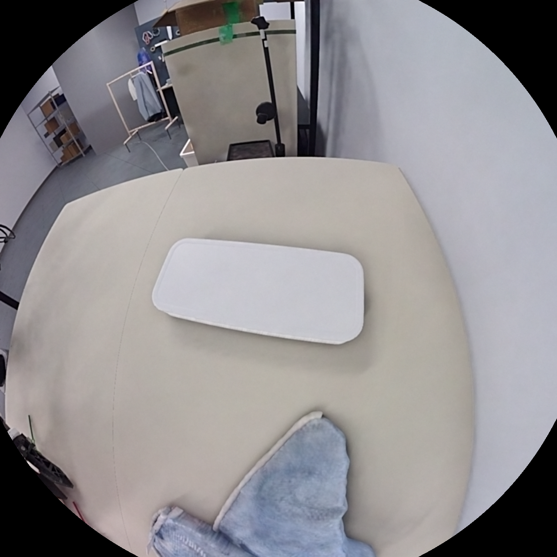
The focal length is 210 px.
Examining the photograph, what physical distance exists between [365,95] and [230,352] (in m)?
0.666

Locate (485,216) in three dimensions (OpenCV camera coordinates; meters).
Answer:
(0.231, -0.069, 0.153)

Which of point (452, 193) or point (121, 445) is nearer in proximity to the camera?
point (121, 445)

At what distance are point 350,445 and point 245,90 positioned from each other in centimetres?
87.8

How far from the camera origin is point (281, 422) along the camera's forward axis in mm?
157

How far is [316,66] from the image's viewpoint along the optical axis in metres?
0.615

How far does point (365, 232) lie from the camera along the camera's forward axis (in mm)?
243

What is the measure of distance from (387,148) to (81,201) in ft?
2.383

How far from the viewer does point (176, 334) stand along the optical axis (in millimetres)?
197

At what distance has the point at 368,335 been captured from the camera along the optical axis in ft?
0.617

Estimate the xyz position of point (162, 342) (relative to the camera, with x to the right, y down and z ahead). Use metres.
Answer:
(-0.119, 0.066, 0.193)

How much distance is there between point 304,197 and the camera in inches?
10.76

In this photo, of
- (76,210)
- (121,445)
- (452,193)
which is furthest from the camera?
(76,210)

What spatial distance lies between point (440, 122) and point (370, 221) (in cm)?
19.9

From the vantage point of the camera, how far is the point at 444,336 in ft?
0.586

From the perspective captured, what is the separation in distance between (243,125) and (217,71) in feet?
0.780

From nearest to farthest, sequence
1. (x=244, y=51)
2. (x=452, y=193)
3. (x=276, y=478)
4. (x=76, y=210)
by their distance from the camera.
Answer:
(x=276, y=478) → (x=452, y=193) → (x=76, y=210) → (x=244, y=51)

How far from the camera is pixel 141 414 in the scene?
0.516ft

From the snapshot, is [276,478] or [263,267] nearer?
[276,478]

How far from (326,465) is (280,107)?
34.36 inches

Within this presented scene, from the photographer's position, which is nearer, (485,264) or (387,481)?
(387,481)

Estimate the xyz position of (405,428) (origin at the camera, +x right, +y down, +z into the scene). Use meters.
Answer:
(0.119, 0.141, 0.142)

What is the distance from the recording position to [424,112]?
0.690 feet
